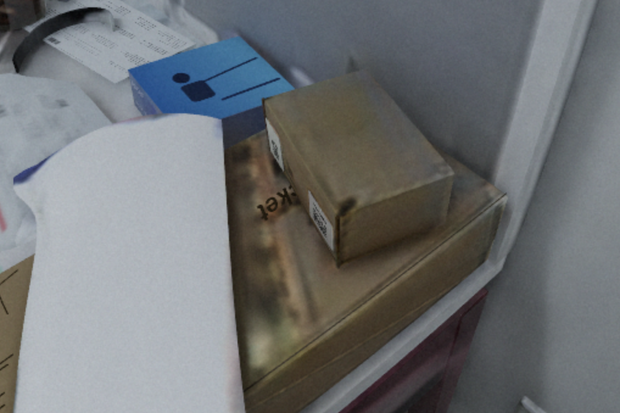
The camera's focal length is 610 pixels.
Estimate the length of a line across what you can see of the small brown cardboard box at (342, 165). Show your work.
Actual size ≈ 9.7 cm
Edges: (295, 193), (414, 125)
Apparent size = √((414 − 295)² + (193 − 125)²) = 137 px
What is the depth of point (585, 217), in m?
0.48
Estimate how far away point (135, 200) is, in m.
0.40
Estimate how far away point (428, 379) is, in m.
0.58
